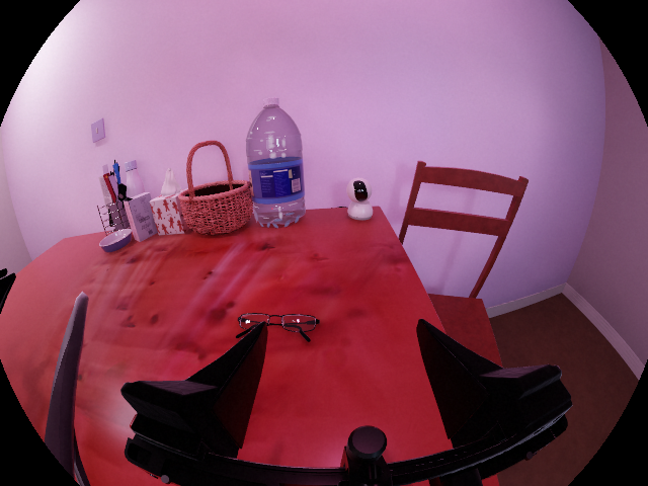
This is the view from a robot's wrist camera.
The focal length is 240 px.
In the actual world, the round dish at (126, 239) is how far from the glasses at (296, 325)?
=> Just about 0.692 m.
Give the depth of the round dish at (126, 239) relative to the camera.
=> It's 0.599 m away.
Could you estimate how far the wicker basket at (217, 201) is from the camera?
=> The wicker basket at (217, 201) sits about 0.577 m away.
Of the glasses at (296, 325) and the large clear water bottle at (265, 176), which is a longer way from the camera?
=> The large clear water bottle is more distant.
